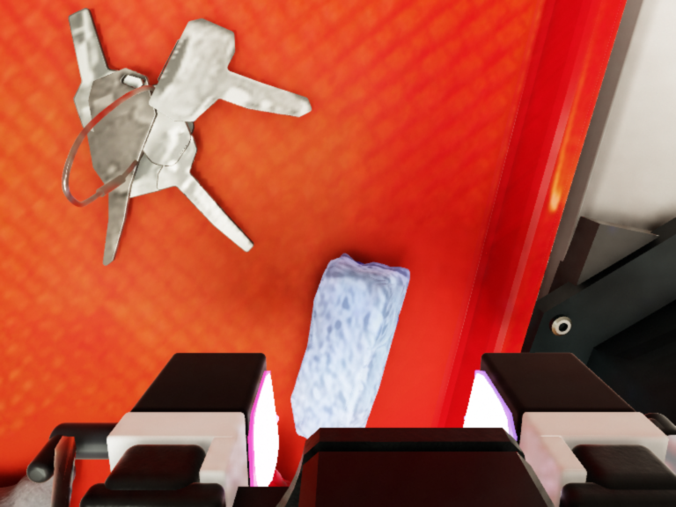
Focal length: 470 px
distance camera the blue sponge at pixel (336, 349)
In centimeters, please.
Approximately 16.8 cm
At what distance from the camera does the silver metallic trinket at pixel (164, 154) appear (centimeters)?
Approximately 15.8 cm
Depth of the spot at pixel (316, 284) from the viewer (centimeters)?
Approximately 18.4 cm
So which is further, the spot at pixel (410, 40) or the spot at pixel (47, 452)?
The spot at pixel (410, 40)
Tell me how far into the scene the spot at pixel (73, 343) sits, measured from the camera. In centimeters, please.
Approximately 18.3 cm
How far back from the lens is the spot at pixel (1, 348) (centimeters)?
Approximately 18.1 cm
The spot at pixel (650, 401) closer than 30 cm to the lens?
Yes
Find the distance between the silver metallic trinket at pixel (164, 154) and the blue sponge at pixel (336, 349). In centimeters, please.
Approximately 9.0 cm
